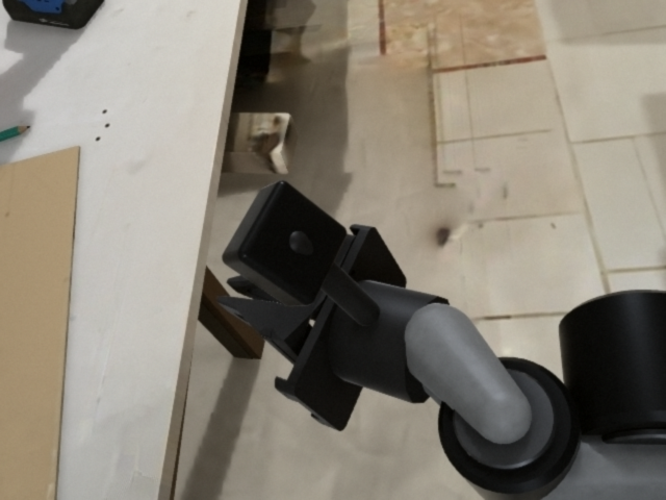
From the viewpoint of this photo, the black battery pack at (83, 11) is 26.3 inches away.
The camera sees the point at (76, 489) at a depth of 16.4 inches.
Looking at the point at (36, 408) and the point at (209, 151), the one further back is the point at (209, 151).
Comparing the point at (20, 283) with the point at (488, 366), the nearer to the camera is the point at (488, 366).
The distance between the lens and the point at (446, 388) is 9.9 inches.
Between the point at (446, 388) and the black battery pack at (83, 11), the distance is 24.7 inches.
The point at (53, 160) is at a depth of 22.6 inches.
